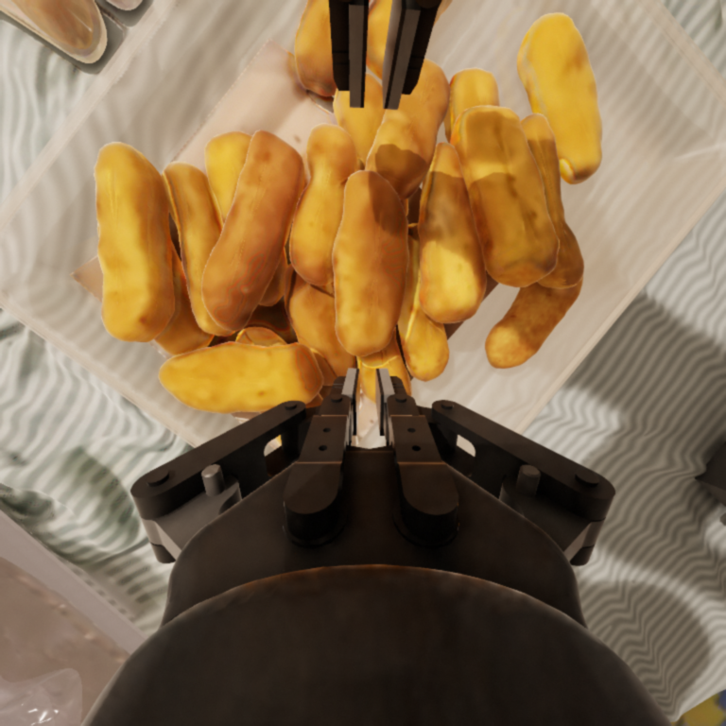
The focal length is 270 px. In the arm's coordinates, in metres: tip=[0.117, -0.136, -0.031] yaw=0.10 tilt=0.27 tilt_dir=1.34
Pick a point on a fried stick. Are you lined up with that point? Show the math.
Fried stick: pixel (362, 333)
Spot straight below the gripper: (361, 375)
Gap right in the image ≈ -0.001 m
Gap up in the image ≈ 0.032 m
Image right, in the arm's axes = (cos(yaw), sin(yaw)) = (cos(0.10), sin(0.10)) = (0.995, 0.100)
Image up, in the arm's axes = (-sin(yaw), cos(yaw)) = (-0.100, 0.995)
Move = gap right × image right + gap up × image up = -0.001 × (0.995, 0.100) + 0.032 × (-0.100, 0.995) = (-0.004, 0.032) m
New position = tip + move = (0.117, -0.136) + (-0.004, 0.032) = (0.113, -0.104) m
Length of the move = √((-0.004)² + 0.032²) = 0.032 m
Lined up (within 0.02 m)? 0.032 ≥ 0.02, so no
